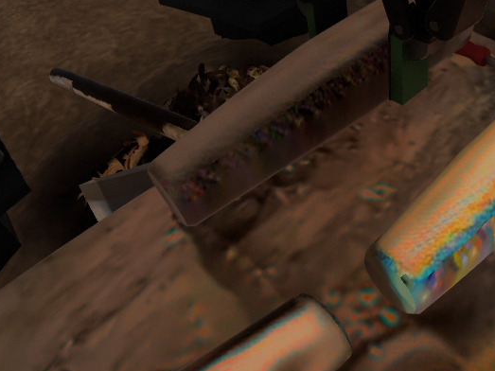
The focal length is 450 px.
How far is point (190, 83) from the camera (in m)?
0.512
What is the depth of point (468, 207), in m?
0.175
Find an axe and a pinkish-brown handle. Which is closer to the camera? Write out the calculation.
Axe: at (62, 77), depth ≈ 67.0 cm
Pinkish-brown handle: at (320, 99), depth ≈ 19.3 cm
Depths: 19.3 < 67.0
Closer: pinkish-brown handle
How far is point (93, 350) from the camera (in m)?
0.202
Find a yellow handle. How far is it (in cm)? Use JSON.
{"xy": [438, 245], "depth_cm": 16.9}
